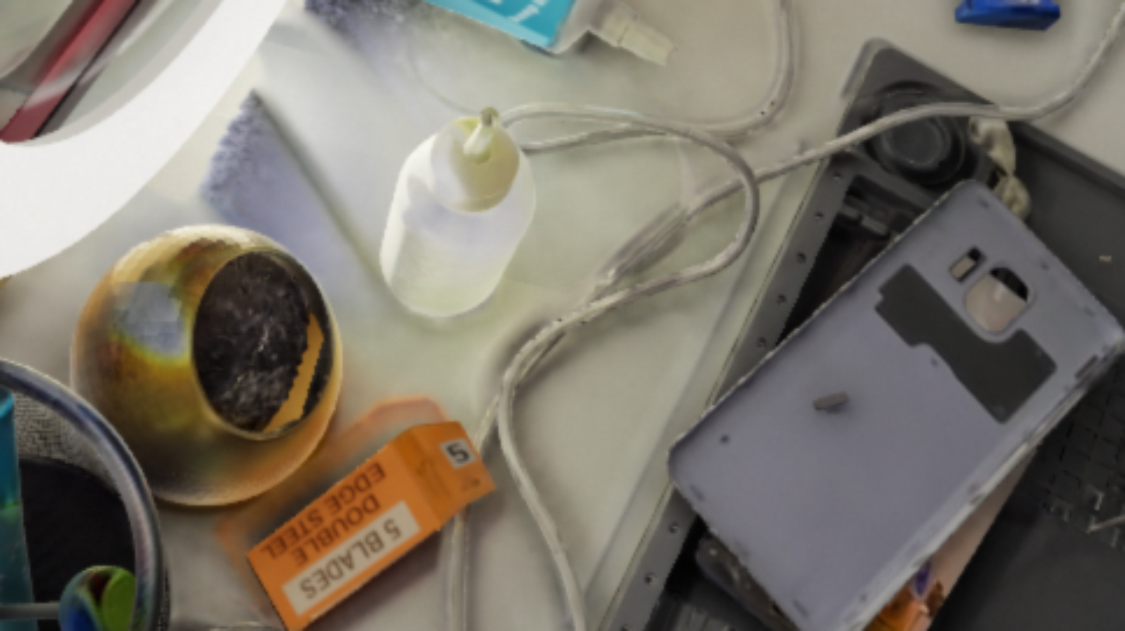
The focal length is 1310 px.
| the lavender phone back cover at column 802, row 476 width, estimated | 72 mm. |
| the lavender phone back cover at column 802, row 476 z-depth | 370 mm. |
